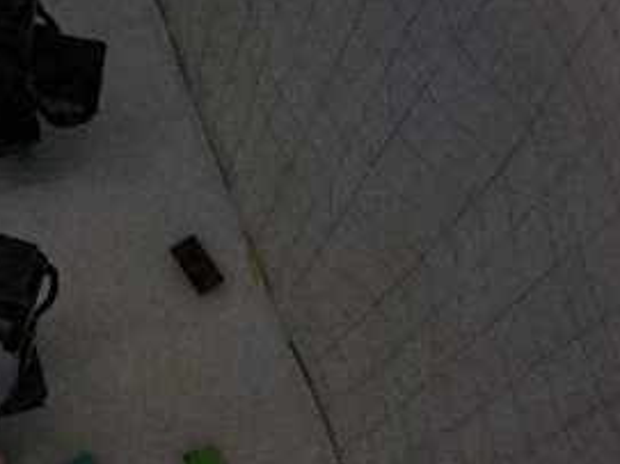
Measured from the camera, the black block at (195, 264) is 5 feet away.
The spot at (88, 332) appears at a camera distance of 5 feet.
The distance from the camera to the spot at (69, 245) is 5 feet.
